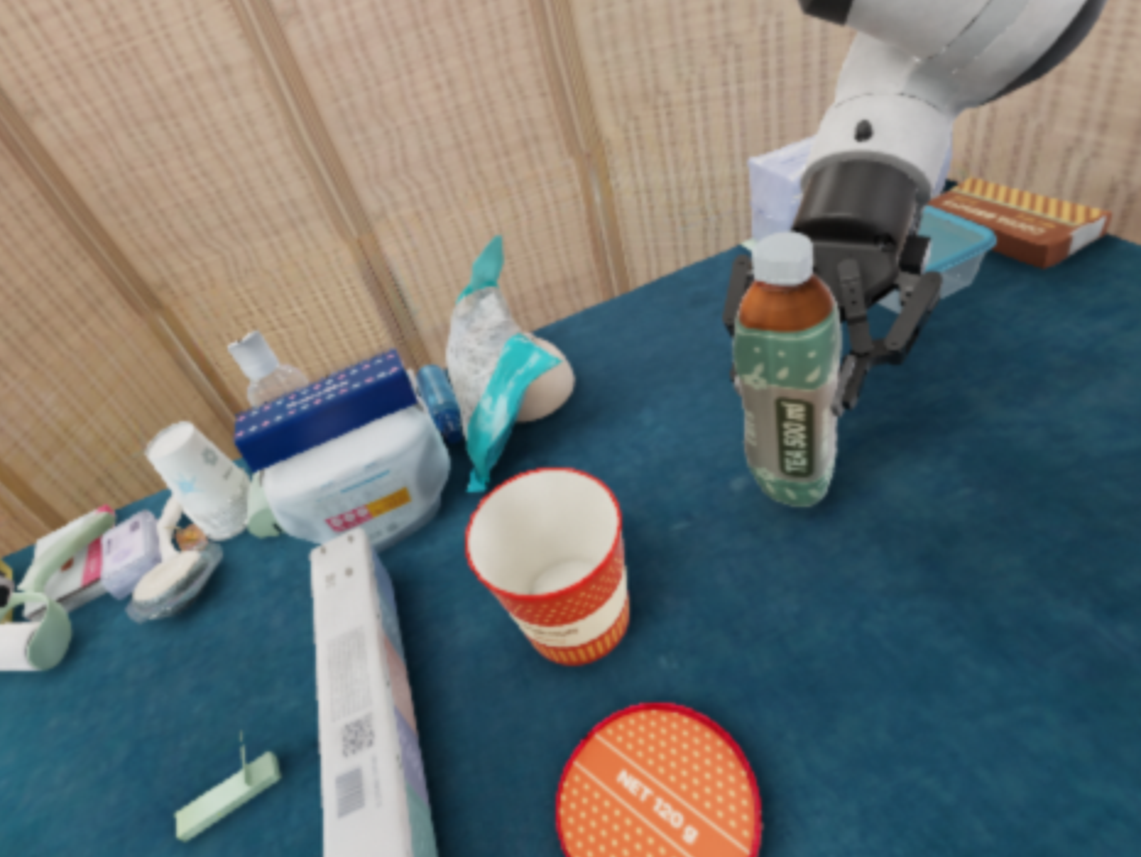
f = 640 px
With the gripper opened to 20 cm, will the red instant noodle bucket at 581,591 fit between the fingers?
yes
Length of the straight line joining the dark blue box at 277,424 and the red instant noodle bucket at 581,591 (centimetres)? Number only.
30.1
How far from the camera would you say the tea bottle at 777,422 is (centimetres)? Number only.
43.4
